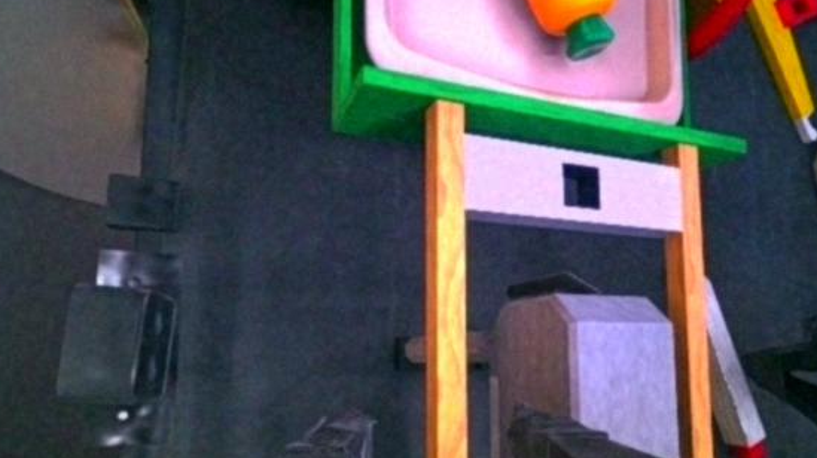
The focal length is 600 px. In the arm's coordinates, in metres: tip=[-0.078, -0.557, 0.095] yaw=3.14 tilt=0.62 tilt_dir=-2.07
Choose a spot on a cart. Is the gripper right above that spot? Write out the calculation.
Cart: at (491, 153)
Spot straight below the gripper: (317, 391)
Gap right in the image: about 0.034 m
Gap up in the image: about 0.085 m
Image right, in the arm's axes = (cos(yaw), sin(yaw)) = (cos(3.14), sin(3.14)) = (-1.000, 0.002)
Image up, in the arm's axes = (-sin(yaw), cos(yaw)) = (-0.002, -1.000)
Move = gap right * image right + gap up * image up = 0.034 * (-1.000, 0.002) + 0.085 * (-0.002, -1.000) = (-0.034, -0.085) m
Goal = tip + move = (-0.078, -0.557) + (-0.034, -0.085) = (-0.112, -0.642) m
Length of the move = sqrt((-0.034)^2 + (-0.085)^2) = 0.092 m
Lined up (within 0.02 m)? 0.092 >= 0.02, so no
